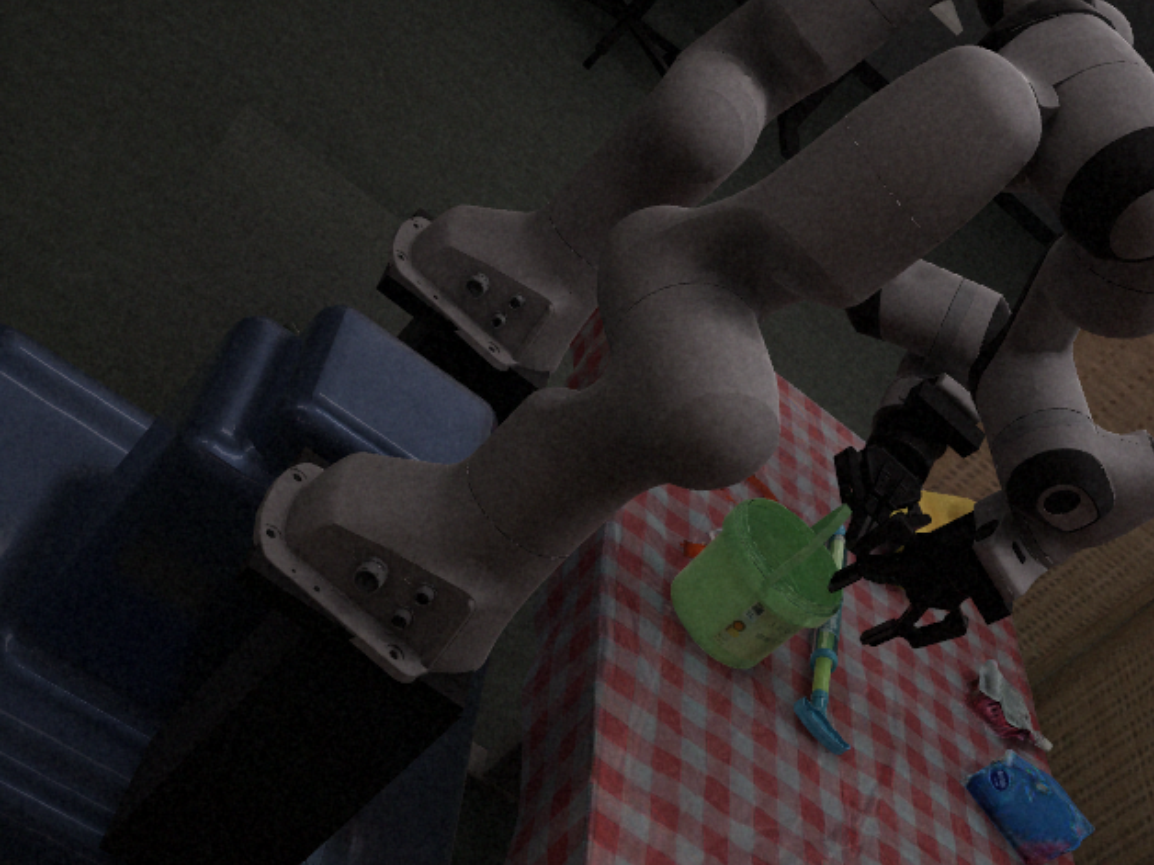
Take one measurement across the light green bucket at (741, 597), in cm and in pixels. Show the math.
True size ≈ 19.4 cm
Opposite edges: (685, 627), (845, 521)
Size in pixels = √((845 - 685)² + (627 - 521)²) = 192 px
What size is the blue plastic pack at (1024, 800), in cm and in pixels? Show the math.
True size ≈ 12.6 cm
Opposite edges: (992, 760), (1065, 853)
Size in pixels = √((1065 - 992)² + (853 - 760)²) = 118 px
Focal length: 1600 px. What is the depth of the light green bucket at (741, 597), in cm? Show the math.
Distance from the camera = focal length · true size / size in pixels = 1600 · 19.4 / 192 = 161.7 cm
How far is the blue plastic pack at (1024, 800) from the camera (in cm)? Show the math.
Distance from the camera = focal length · true size / size in pixels = 1600 · 12.6 / 118 = 170.8 cm
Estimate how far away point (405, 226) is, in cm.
170.0
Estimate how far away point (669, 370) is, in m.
1.085
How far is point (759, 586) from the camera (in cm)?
155.2
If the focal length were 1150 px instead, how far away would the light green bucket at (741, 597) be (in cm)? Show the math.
Distance from the camera = focal length · true size / size in pixels = 1150 · 19.4 / 192 = 116.2 cm
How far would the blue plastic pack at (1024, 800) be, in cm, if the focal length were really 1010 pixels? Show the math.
Distance from the camera = focal length · true size / size in pixels = 1010 · 12.6 / 118 = 107.8 cm
